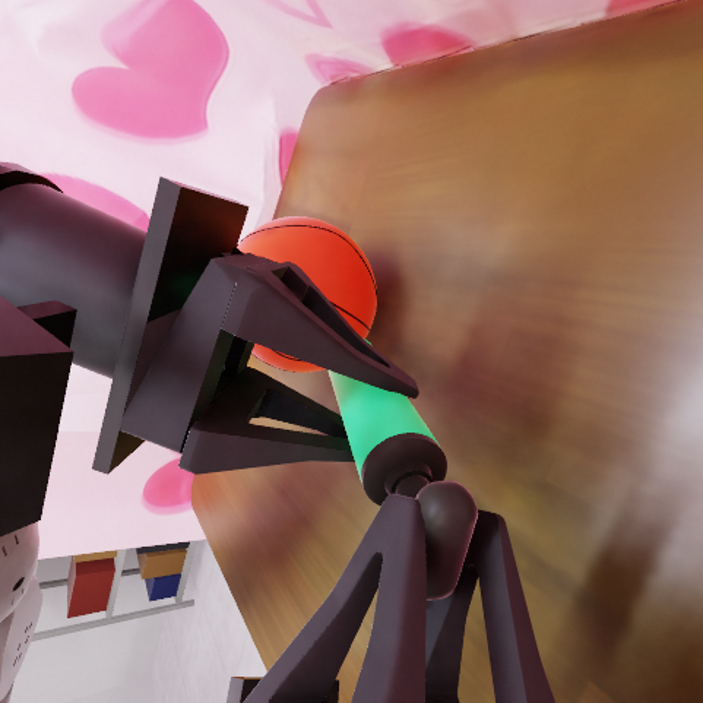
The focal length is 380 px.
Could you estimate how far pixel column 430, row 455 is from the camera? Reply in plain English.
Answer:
Roughly 4.7 inches from the viewpoint.
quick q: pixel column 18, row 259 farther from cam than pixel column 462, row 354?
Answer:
No.
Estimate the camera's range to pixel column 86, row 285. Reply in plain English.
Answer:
Roughly 5.0 inches.
